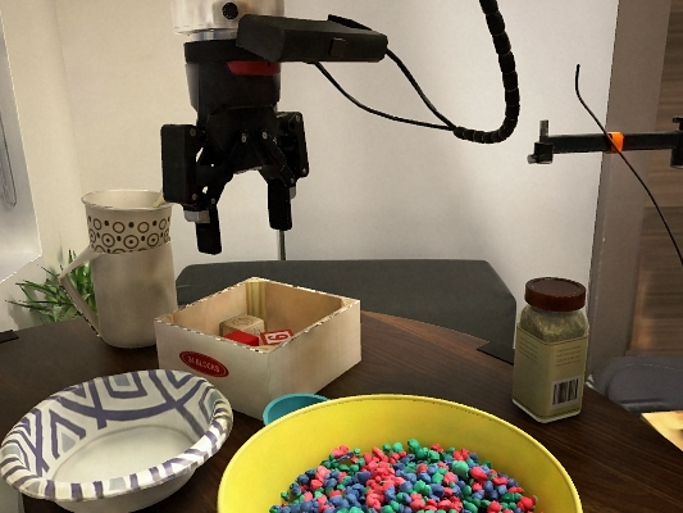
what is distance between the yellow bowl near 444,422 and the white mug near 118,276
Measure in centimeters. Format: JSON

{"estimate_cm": 36.3}

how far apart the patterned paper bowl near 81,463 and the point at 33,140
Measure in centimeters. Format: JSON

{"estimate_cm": 134.7}

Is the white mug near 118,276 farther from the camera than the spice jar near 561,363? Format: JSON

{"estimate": true}

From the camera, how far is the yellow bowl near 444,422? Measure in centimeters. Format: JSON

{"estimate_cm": 39.2}

